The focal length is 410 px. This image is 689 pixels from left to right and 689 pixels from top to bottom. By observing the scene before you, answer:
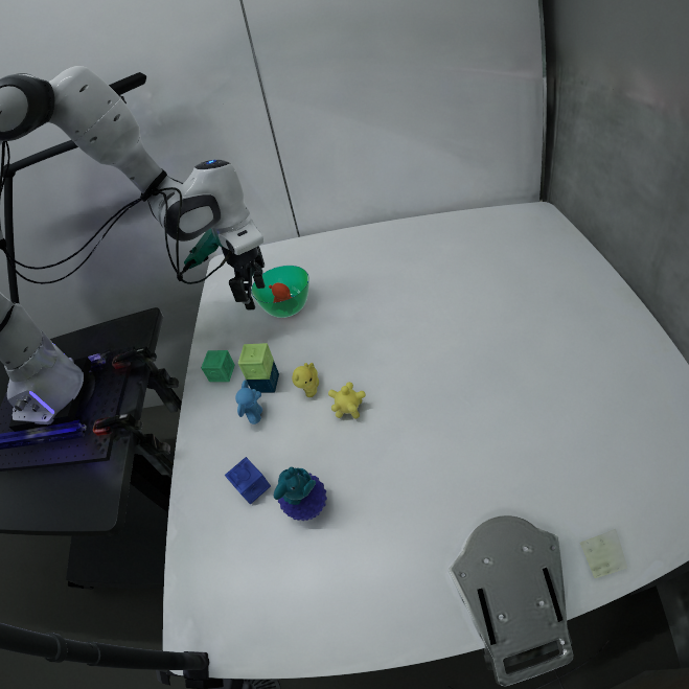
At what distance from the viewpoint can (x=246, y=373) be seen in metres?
0.826

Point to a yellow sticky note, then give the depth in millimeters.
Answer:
(609, 550), 527 millimeters

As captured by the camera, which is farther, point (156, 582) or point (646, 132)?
point (156, 582)

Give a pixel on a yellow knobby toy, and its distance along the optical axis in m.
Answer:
[346, 395], 0.778 m

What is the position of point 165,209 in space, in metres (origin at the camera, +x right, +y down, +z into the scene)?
(-0.323, -0.245, 0.658)

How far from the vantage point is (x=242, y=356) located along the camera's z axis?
816mm

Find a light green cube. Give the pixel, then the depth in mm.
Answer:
[253, 367], 809 mm

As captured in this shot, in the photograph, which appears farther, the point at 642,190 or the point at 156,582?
the point at 156,582

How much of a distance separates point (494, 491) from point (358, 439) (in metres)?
0.276

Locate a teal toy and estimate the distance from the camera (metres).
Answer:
(288, 480), 0.572 metres

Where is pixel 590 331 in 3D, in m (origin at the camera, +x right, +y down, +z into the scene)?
(0.595, -0.030, 0.858)

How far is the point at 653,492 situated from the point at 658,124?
2.656 ft

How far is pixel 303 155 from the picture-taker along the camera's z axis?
3.625 ft

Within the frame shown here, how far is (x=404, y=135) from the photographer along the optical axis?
1091 millimetres

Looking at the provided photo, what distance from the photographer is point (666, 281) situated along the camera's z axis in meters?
0.781

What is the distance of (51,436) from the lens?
0.695m

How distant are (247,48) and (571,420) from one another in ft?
3.869

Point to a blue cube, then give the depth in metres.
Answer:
(256, 486), 0.686 metres

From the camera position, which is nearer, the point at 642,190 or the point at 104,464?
the point at 104,464

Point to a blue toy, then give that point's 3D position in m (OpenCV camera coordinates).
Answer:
(251, 404), at (-0.184, 0.118, 0.784)

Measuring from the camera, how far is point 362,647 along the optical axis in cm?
50.3

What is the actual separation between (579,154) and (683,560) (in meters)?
1.123

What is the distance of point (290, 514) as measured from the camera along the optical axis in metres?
0.629
